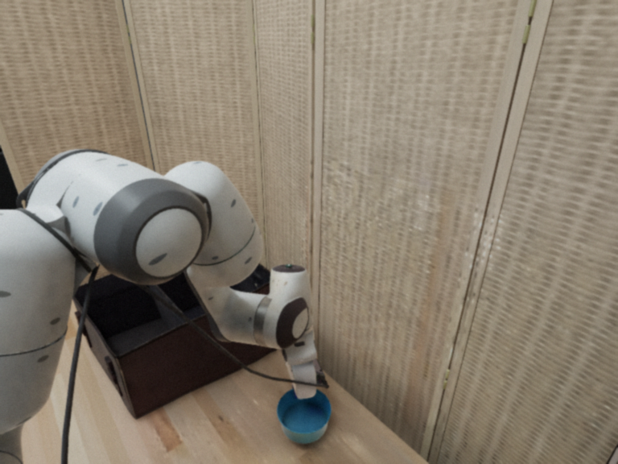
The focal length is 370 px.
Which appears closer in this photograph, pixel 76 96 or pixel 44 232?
pixel 44 232

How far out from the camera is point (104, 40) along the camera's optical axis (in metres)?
1.12

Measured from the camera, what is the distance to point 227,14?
3.557 ft

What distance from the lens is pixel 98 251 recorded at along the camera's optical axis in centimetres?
32.9

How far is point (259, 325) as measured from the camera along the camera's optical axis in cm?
67.2

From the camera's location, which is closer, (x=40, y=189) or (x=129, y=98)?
(x=40, y=189)

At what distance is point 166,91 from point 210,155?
0.24 meters

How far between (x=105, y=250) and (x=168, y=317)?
78.0cm

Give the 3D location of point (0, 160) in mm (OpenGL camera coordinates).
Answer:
(-1367, 315, -1656)

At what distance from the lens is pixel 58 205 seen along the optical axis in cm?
35.5

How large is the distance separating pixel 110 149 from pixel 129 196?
1.06m

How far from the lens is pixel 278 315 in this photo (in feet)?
2.19

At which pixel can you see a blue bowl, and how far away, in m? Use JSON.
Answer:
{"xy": [306, 417], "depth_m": 0.836}

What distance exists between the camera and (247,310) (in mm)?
688

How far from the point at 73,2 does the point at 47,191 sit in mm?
989

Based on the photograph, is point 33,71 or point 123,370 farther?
point 33,71

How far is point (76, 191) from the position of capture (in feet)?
1.14

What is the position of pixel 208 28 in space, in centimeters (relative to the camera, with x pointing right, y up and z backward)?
(-30.0, 60.3, -111.0)
